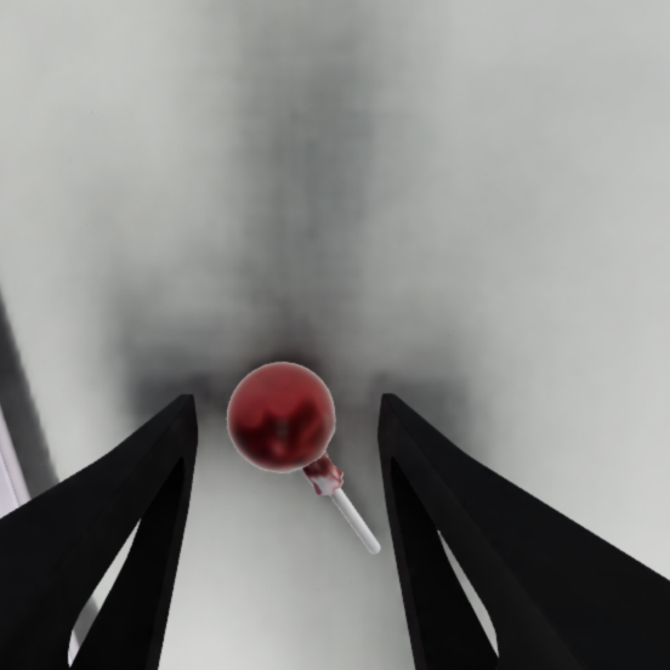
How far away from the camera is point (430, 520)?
0.101 m

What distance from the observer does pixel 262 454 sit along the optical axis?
4.29 inches

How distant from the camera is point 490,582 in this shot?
61mm

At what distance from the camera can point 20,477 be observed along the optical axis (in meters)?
0.119

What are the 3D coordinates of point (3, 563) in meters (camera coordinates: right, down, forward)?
(-0.038, 0.025, 0.050)

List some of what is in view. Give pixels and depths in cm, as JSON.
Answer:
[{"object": "red lollipop", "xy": [265, 408], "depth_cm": 10.8}]

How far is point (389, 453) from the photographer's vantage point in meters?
0.108

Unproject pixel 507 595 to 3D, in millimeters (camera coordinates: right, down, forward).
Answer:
(18, 28, 57)

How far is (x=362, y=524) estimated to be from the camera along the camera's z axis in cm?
14.7

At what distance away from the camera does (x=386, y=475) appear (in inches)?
4.35

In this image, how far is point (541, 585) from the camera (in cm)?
5.3

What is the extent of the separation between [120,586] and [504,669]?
67mm
